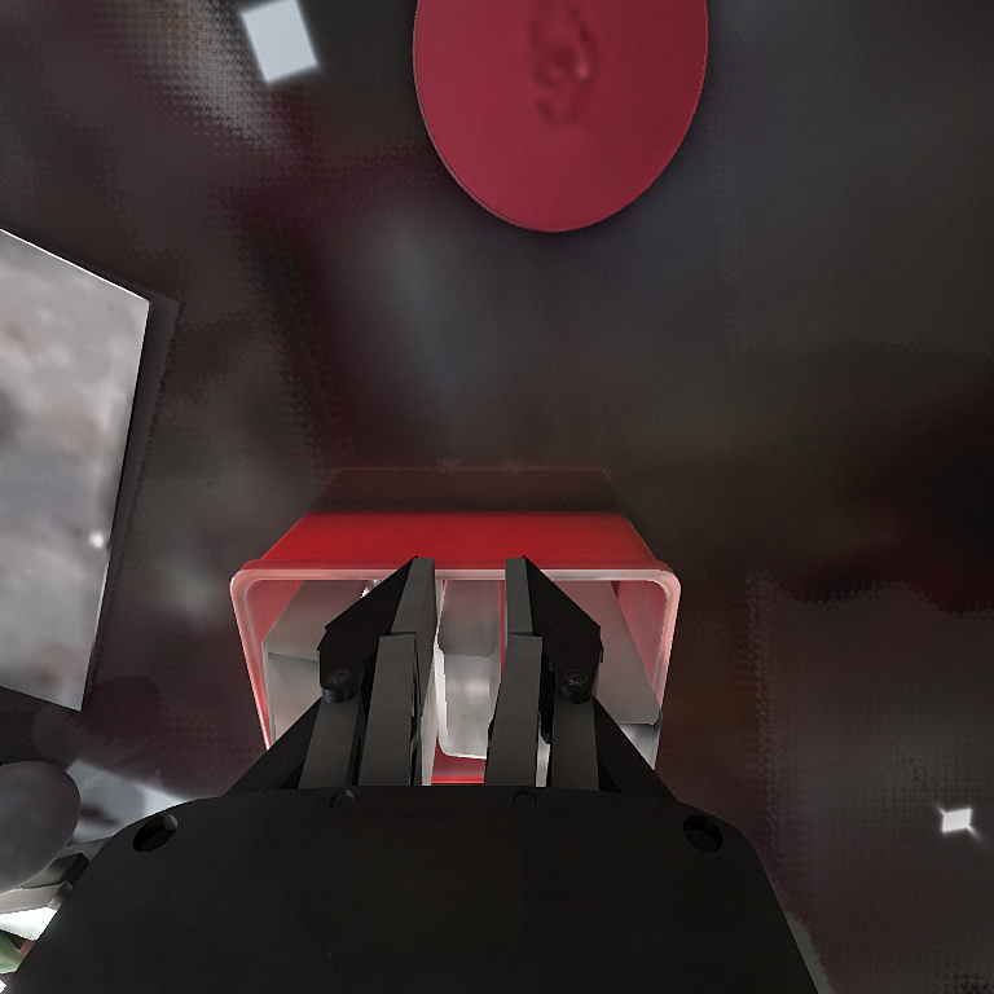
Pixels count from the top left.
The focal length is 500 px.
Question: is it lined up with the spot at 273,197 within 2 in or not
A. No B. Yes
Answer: A

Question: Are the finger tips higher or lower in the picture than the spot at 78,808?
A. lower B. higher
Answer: B

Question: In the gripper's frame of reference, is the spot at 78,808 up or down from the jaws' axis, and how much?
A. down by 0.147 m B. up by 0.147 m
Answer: A

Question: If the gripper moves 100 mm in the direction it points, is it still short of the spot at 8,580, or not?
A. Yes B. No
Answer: B

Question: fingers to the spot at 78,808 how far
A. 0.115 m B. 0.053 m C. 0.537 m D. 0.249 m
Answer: D

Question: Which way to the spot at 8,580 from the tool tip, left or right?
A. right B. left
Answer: B

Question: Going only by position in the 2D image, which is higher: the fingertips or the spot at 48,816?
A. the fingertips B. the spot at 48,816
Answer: A

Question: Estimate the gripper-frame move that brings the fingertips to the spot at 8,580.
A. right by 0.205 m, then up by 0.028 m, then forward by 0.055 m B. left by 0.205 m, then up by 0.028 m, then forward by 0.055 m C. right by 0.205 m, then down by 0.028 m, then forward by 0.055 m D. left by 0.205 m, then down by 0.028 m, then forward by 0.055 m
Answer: D

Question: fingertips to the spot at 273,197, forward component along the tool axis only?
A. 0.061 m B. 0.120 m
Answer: A

